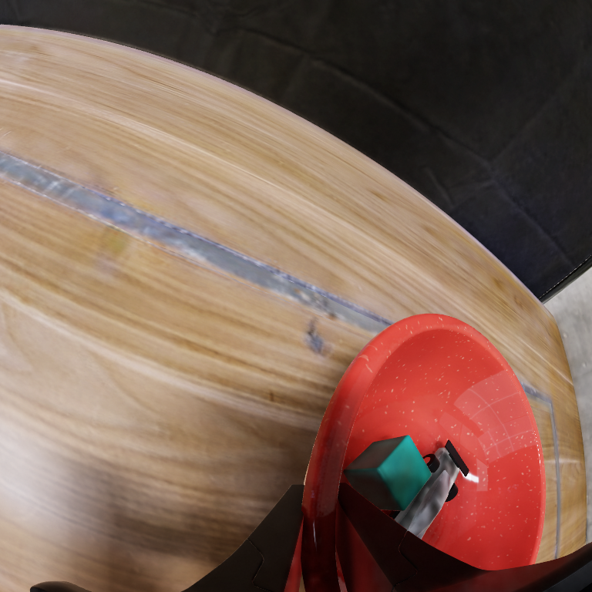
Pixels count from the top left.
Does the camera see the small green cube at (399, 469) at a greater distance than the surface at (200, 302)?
nope

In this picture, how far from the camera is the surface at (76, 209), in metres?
0.144 m.

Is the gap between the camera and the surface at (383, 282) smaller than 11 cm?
nope

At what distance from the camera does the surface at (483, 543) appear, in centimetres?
It's about 11.0 cm away.

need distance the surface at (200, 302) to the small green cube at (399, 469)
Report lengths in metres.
0.127 m

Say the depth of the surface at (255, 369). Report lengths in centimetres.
Depth: 15.5 cm.

